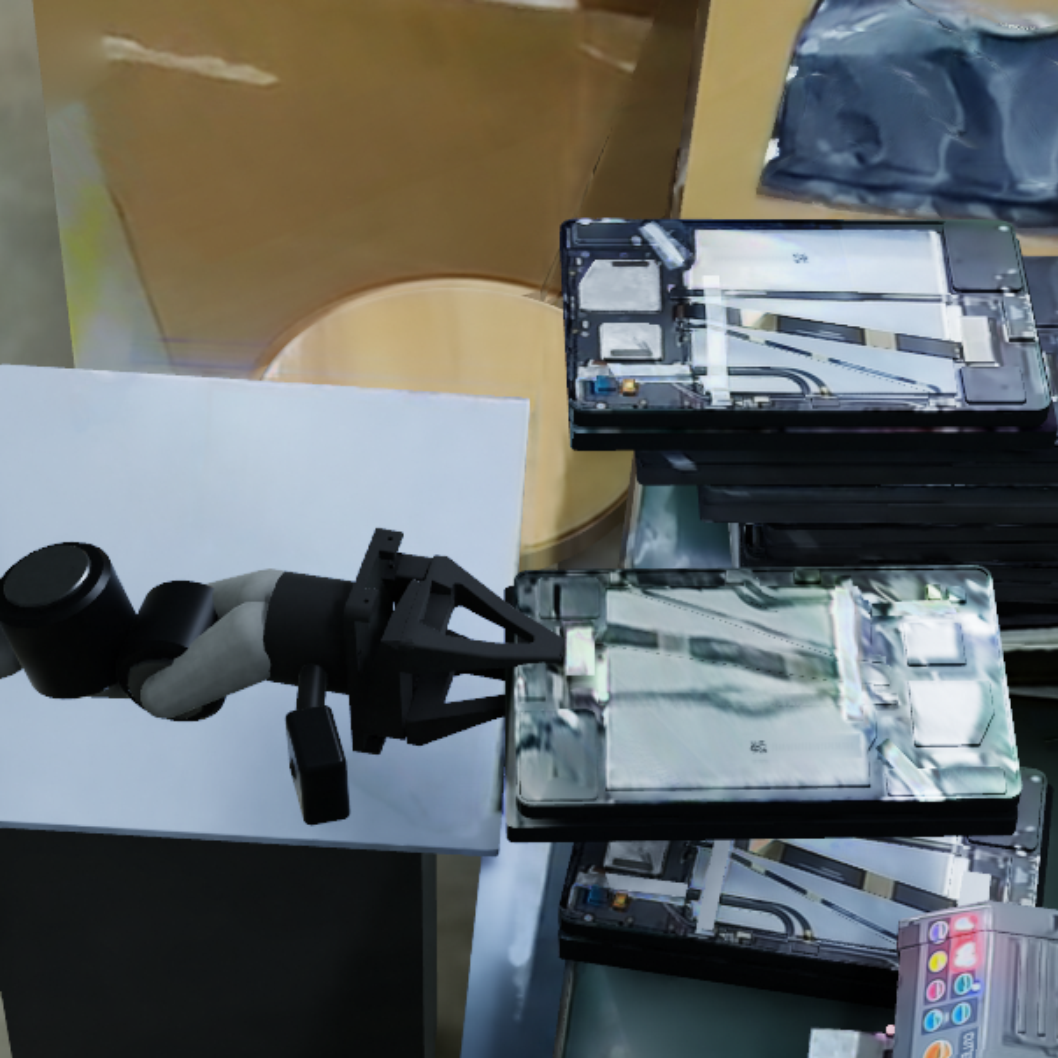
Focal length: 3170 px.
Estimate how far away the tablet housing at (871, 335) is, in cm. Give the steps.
Actual span ≈ 24.2 cm
Edges: (564, 335), (1038, 335)
Apparent span = 1038 - 564 = 474 px
Depth = focal length × actual span / apparent span = 3170 × 24.2 / 474 = 161.8 cm
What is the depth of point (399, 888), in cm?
220.0
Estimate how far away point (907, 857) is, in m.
1.66
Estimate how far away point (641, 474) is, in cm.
160.7
